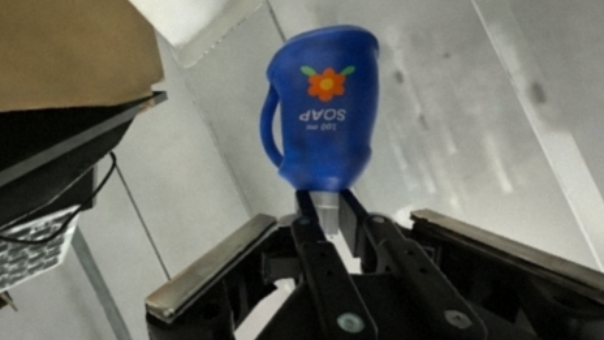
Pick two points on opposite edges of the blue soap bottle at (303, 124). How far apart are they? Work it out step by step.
Physical span ≈ 7.0 cm
Endpoints: (260, 119), (372, 134)
Span in the image = sqrt((372 - 260)^2 + (134 - 119)^2) = 113 px
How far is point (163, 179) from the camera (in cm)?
90.2
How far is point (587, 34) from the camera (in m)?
0.59
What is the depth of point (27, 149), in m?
0.21
